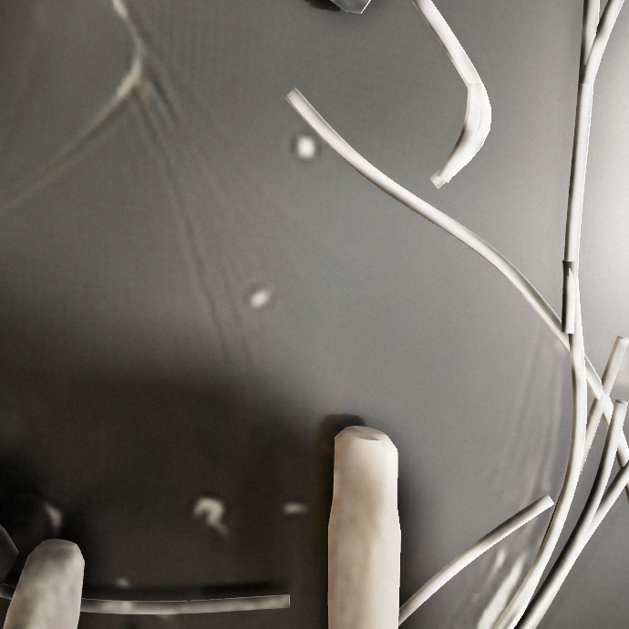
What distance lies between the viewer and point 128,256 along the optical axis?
0.288ft

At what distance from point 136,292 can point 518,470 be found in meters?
0.05

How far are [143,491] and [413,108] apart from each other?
5.6 cm

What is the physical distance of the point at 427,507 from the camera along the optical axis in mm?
97

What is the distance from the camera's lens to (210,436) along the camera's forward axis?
9.4cm

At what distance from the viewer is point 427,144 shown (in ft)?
0.28

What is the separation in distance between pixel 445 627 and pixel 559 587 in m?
0.02

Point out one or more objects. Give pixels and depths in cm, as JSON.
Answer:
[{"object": "slim beige stick", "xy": [358, 506], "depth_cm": 8.9}, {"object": "white strand", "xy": [531, 616], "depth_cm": 9.8}, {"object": "thin forked strand", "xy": [592, 34], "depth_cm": 7.8}]

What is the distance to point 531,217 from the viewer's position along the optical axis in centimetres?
8.6

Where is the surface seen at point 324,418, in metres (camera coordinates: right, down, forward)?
(0.001, 0.013, 0.093)

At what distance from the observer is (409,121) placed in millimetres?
83

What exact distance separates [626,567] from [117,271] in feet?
0.24

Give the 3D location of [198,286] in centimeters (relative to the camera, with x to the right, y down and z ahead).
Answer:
(-1.3, -0.3, 8.9)

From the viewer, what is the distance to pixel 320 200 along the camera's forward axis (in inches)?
3.38

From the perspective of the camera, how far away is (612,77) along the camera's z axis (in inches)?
3.22
